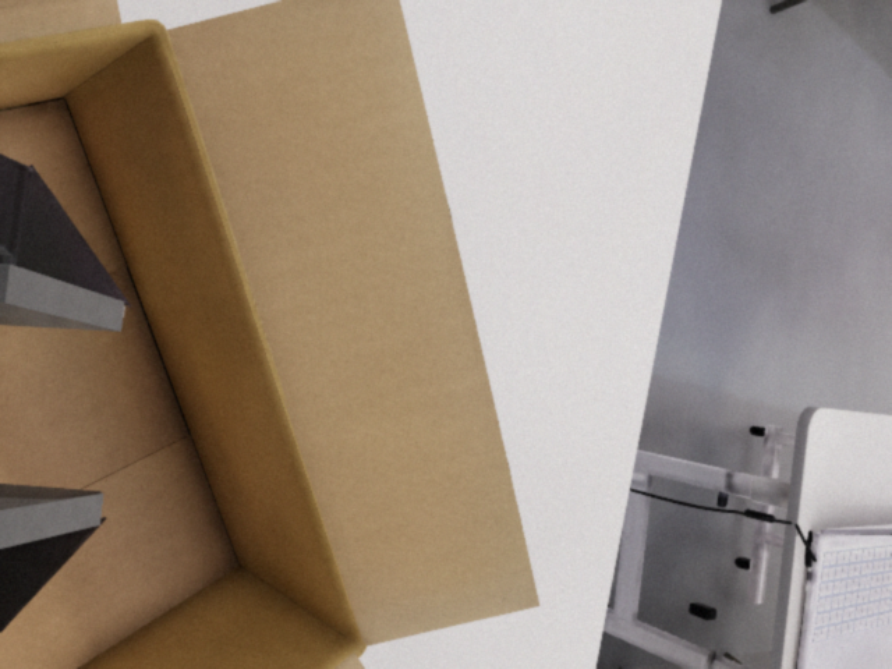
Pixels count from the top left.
The z-distance from the camera to the surface at (91, 613) is 317 mm.
The axial distance from the jaws to the surface at (17, 82) is 72 mm.
The left/right gap between the gripper fingers and the surface at (17, 82) measures 60 mm left.
